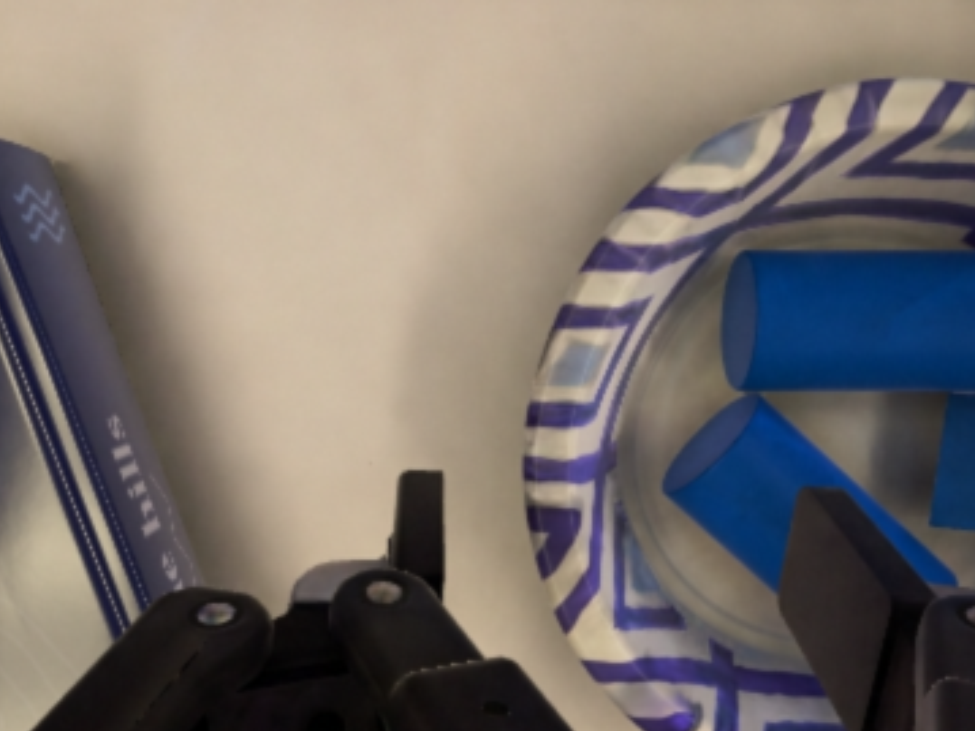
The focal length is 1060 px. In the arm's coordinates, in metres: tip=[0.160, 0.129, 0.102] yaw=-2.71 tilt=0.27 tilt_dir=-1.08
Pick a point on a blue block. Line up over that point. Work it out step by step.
Blue block: pixel (813, 313)
Spot straight below the gripper: (577, 475)
Error right in the picture ≈ 0.045 m
Error up in the picture ≈ 0.035 m
Picture right, in the arm's axes = (cos(yaw), sin(yaw)) = (cos(-2.71), sin(-2.71)) = (-0.908, -0.418)
Picture up, in the arm's axes = (-sin(yaw), cos(yaw)) = (0.418, -0.908)
Move = error right * picture right + error up * picture up = 0.045 * (-0.908, -0.418) + 0.035 * (0.418, -0.908) = (-0.026, -0.051) m
New position = tip + move = (0.160, 0.129) + (-0.026, -0.051) = (0.134, 0.078) m
Length of the move = sqrt((-0.026)^2 + (-0.051)^2) = 0.057 m
Lined up to begin with (within 0.02 m)? 0.057 >= 0.02, so no
